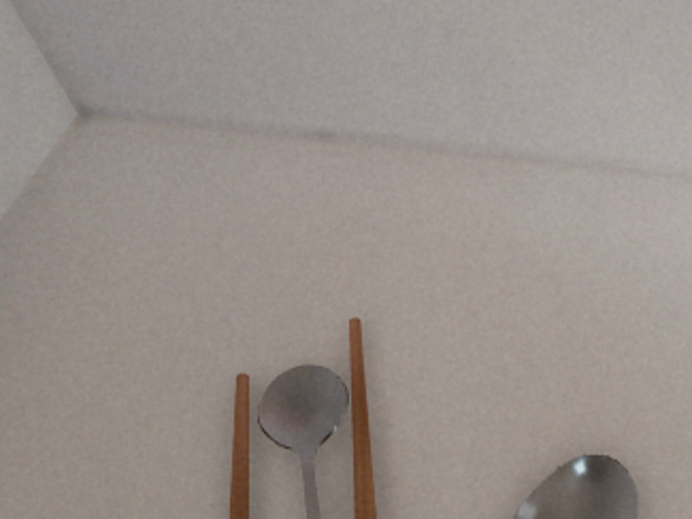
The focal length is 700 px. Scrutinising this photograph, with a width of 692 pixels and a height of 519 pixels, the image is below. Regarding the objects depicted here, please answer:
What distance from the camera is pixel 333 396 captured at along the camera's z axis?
25.8cm

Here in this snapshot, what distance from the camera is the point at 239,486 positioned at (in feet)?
0.791

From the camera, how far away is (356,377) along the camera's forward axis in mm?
258

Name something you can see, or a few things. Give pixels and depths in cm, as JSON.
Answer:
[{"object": "small silver spoon", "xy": [305, 422], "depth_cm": 25.6}]

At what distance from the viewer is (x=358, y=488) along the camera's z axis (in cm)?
22.8
